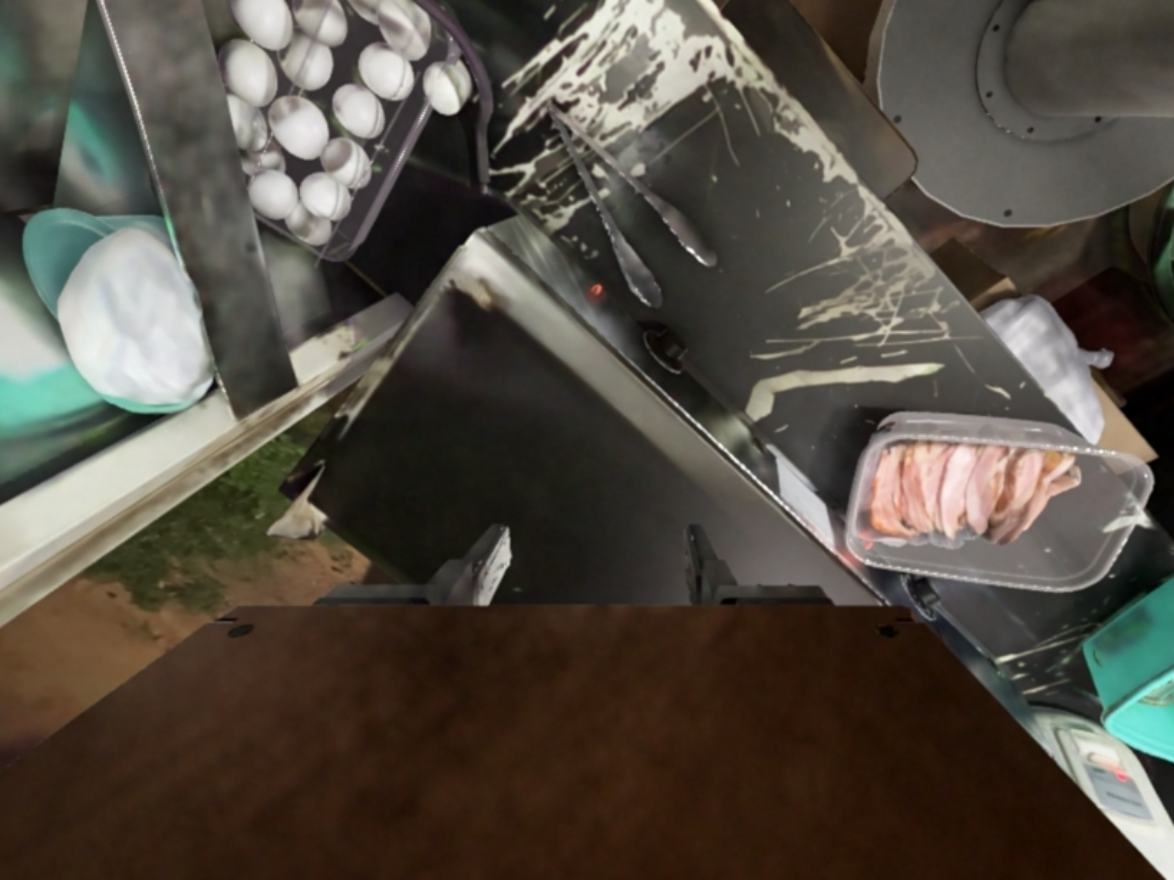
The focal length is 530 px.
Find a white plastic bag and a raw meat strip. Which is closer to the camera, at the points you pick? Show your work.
White plastic bag: pixel (135, 320), depth ≈ 32.9 cm
Raw meat strip: pixel (1019, 475), depth ≈ 51.1 cm
Comparison: 32.9 < 51.1
Closer to the camera: white plastic bag
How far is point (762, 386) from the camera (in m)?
0.58
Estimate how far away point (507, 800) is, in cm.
7.2
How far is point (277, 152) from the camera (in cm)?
53.9
